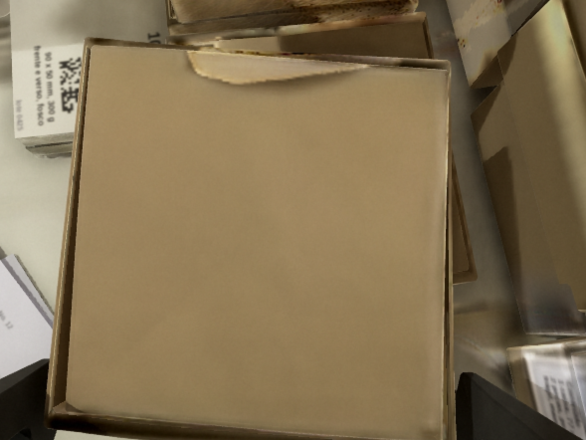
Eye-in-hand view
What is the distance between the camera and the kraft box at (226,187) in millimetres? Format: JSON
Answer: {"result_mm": 103}
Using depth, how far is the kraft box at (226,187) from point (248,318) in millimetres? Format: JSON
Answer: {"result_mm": 26}
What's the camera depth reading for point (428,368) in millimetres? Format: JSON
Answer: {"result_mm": 98}
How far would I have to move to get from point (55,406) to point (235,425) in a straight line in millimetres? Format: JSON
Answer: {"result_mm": 35}
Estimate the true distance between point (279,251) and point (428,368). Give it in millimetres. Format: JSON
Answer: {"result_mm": 36}
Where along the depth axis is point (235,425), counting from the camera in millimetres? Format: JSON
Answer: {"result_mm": 96}
